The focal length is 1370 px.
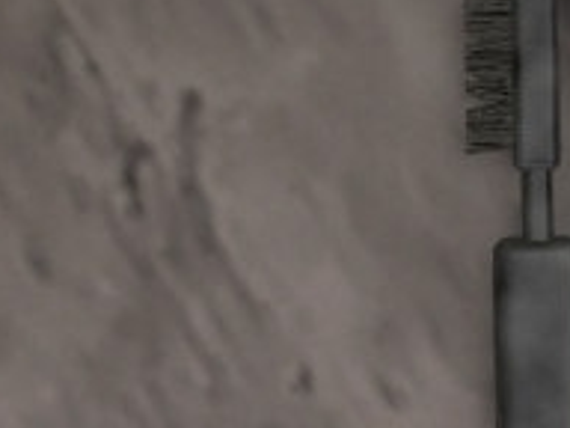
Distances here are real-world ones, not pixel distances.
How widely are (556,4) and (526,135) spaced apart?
0.082 feet

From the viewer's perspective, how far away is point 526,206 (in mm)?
248

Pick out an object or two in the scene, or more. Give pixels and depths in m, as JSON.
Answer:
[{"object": "small dark grey brush", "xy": [529, 286], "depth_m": 0.246}]

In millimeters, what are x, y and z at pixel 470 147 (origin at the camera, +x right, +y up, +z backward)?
(35, 13, -254)

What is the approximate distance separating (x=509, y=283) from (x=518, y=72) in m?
0.04

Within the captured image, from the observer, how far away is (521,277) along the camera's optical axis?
9.69 inches

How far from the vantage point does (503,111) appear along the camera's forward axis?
0.25 m

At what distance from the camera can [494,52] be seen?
0.816 ft

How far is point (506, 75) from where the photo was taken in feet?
0.82

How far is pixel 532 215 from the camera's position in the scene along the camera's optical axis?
0.811 ft

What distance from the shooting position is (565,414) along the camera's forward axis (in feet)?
0.80

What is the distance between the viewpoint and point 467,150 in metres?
0.25

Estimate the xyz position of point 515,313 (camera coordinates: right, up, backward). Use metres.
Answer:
(0.042, -0.018, -0.246)

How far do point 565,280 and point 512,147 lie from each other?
0.03 meters

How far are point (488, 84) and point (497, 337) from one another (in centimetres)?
4.6
